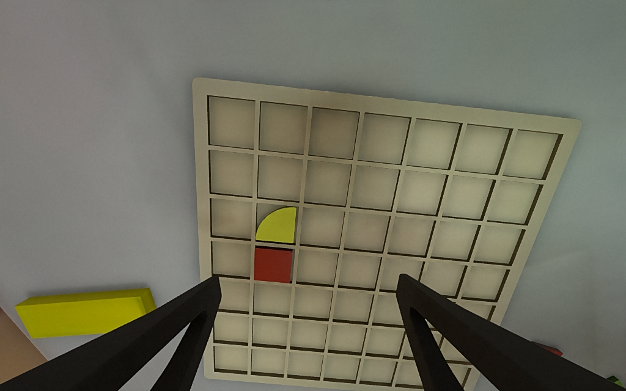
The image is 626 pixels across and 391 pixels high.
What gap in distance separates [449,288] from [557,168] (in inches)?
3.87

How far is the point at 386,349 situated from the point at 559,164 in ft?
0.555

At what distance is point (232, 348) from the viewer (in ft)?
0.553

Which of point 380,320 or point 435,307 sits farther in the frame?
point 380,320

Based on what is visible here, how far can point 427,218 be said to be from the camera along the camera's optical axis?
0.136 m

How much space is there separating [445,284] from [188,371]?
0.519ft

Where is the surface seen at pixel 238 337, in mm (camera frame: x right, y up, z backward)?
(-58, -110, -166)

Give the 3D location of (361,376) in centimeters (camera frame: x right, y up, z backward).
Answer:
(4.0, -14.8, -17.6)

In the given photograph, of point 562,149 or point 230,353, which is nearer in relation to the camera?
point 562,149

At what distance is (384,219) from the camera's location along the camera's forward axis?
0.457 feet

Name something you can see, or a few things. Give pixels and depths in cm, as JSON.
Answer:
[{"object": "red square tile", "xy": [274, 266], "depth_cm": 14.5}, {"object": "yellow block", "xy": [34, 311], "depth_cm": 15.3}, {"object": "yellow quarter round tile", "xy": [272, 226], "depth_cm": 13.7}]

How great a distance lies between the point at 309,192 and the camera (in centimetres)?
13.5

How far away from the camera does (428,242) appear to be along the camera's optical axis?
0.471 ft

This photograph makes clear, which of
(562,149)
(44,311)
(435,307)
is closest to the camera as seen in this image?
(435,307)

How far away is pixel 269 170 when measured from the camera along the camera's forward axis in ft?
0.432

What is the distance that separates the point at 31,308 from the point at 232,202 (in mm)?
167

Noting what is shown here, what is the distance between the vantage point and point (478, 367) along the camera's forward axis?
0.189 ft

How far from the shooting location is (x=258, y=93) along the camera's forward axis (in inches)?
4.65
